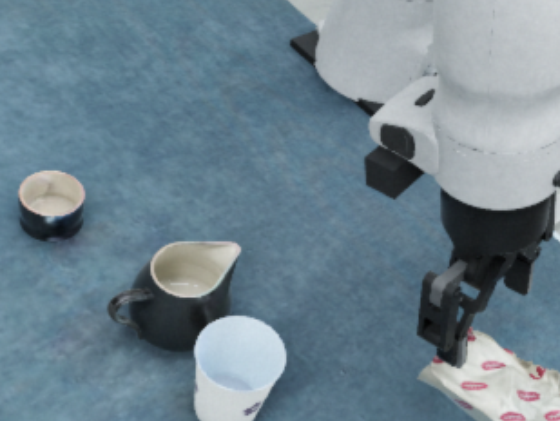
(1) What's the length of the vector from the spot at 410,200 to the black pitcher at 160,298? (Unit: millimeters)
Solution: approx 343 millimetres
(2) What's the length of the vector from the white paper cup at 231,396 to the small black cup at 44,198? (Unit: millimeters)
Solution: approx 303 millimetres
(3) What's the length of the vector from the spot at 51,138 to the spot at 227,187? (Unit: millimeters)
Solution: approx 182 millimetres
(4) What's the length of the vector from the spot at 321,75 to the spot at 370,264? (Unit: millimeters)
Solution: approx 286 millimetres
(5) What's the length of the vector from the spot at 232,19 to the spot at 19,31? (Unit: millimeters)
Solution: approx 253 millimetres
